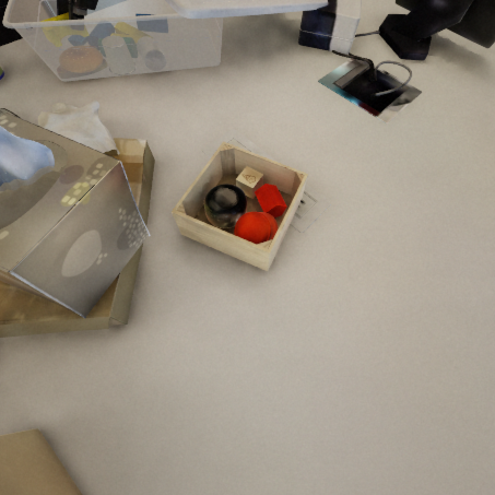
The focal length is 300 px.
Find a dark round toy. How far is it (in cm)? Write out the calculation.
Position in the image: (222, 203)
Edges: (225, 183), (225, 228)
Apparent size = 228 - 183 = 45 px
Physical size: about 6.1 cm
Distance from the camera = focal length * physical size / apparent size = 300 * 6.1 / 45 = 40.7 cm
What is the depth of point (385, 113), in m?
0.579
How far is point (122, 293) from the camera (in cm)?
33.4
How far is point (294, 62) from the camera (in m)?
0.638
